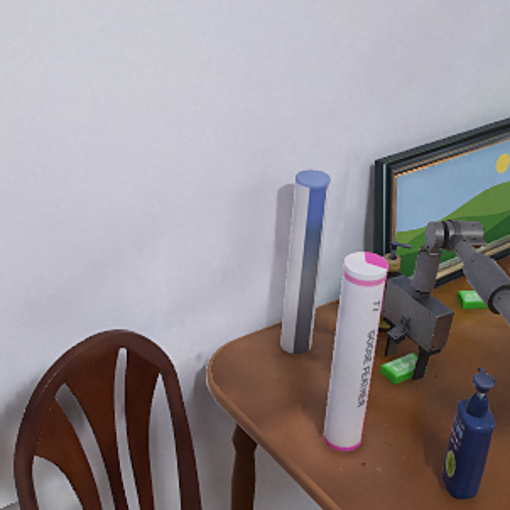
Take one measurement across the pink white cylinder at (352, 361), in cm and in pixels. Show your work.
Real span ≈ 7.0 cm
Edges: (333, 359), (373, 365)
Apparent span = √((373 − 333)² + (365 − 359)²) = 40 px
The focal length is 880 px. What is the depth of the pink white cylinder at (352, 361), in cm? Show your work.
Distance from the camera = focal length × real span ÷ apparent span = 880 × 7.0 ÷ 40 = 154.0 cm
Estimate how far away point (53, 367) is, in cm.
142.7
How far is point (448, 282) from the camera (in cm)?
209.4
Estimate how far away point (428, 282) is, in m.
1.681
